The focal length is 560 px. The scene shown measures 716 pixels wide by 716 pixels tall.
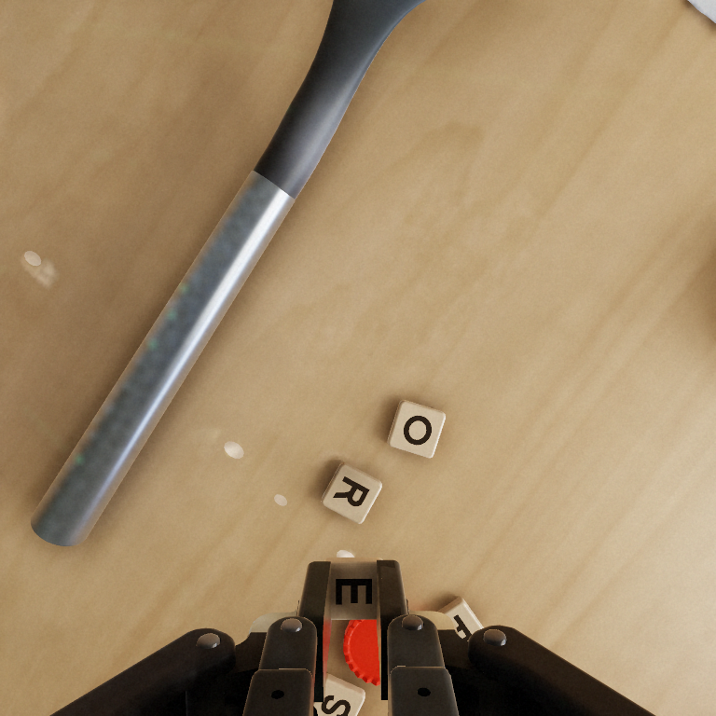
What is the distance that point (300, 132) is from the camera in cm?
19.1

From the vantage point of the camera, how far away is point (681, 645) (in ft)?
0.75

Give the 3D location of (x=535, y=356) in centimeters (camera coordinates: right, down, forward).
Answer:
(7.0, -0.1, 22.2)

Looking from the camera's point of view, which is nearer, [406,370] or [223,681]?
[223,681]

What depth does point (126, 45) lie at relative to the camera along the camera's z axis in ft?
0.71

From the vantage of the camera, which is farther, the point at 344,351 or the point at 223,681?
the point at 344,351

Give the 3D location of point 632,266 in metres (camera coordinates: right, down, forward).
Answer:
(0.106, -0.036, 0.219)

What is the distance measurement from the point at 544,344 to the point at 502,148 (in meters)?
0.08

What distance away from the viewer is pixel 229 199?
0.724ft

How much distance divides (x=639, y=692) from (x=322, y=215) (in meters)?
0.23

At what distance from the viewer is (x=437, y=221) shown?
22.0cm

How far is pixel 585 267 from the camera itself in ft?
0.72

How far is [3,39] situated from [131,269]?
0.330 ft

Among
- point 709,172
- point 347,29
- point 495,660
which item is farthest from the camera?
point 709,172

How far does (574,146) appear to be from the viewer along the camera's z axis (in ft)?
0.71

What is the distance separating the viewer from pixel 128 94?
0.22m

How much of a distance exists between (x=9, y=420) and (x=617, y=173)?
259 mm
